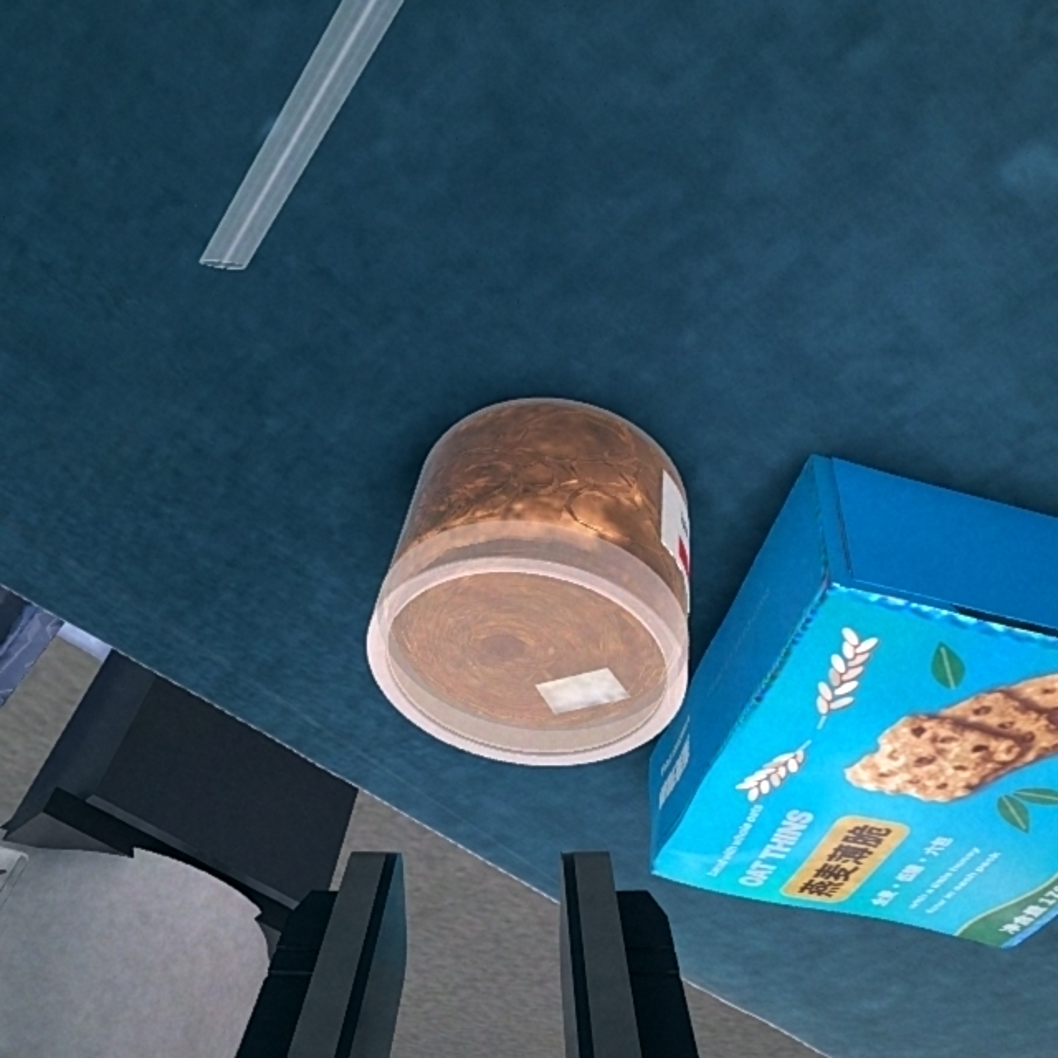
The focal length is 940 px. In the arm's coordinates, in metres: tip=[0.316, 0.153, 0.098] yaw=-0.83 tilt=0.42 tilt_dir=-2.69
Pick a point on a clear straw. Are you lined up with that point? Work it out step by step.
Clear straw: pixel (356, 25)
Where the gripper would land: (580, 330)
Gap right in the image ≈ -0.049 m
Gap up in the image ≈ 0.074 m
Image right, in the arm's axes = (cos(yaw), sin(yaw)) = (cos(-0.83), sin(-0.83)) = (0.675, -0.738)
Image up, in the arm's axes = (-sin(yaw), cos(yaw)) = (0.738, 0.675)
Move = gap right × image right + gap up × image up = -0.049 × (0.675, -0.738) + 0.074 × (0.738, 0.675) = (0.022, 0.086) m
Target = tip + move = (0.316, 0.153) + (0.022, 0.086) = (0.338, 0.239) m
Length of the move = √(0.022² + 0.086²) = 0.089 m
Lined up (within 0.02 m)? 0.089 ≥ 0.02, so no
